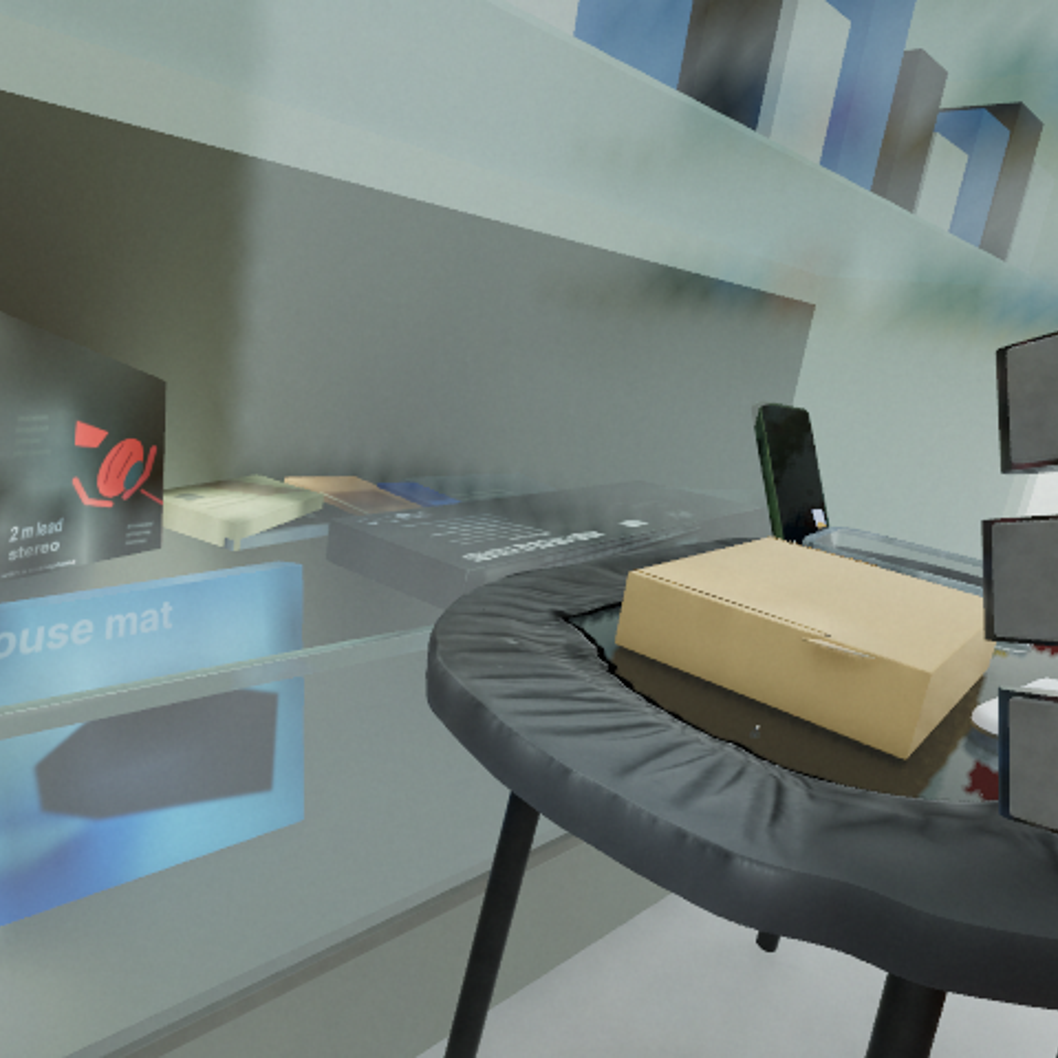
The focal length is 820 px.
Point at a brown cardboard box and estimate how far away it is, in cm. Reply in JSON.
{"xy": [854, 649], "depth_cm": 39.2}
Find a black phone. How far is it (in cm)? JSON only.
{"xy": [803, 479], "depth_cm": 78.8}
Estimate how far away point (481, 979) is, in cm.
54.3
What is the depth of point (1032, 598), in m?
0.18
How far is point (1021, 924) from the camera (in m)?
0.27
